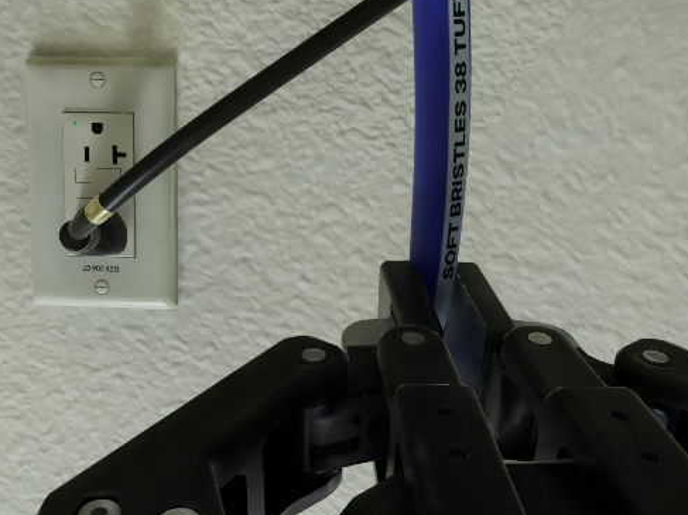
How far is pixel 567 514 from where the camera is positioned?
0.296ft

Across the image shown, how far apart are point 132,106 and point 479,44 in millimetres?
161

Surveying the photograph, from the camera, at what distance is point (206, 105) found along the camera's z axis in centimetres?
33.2

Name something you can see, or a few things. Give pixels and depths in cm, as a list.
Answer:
- toothbrush (438,195): 15.1 cm
- power cord (151,162): 24.7 cm

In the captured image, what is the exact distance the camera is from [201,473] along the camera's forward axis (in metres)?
0.090

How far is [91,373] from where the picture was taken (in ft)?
1.130

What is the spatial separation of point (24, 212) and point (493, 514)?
313mm

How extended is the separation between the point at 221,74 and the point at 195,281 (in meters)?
0.099

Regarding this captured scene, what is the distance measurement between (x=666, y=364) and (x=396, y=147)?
8.91 inches

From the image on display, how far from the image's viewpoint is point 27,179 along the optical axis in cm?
33.4

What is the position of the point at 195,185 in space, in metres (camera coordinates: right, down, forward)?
(-0.071, -0.034, 0.336)

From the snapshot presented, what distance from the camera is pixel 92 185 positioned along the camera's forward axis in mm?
327

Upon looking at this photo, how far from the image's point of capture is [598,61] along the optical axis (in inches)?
13.13

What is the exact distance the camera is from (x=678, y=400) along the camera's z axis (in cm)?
11.8

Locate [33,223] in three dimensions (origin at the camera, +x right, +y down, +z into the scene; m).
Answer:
(-0.149, -0.016, 0.330)
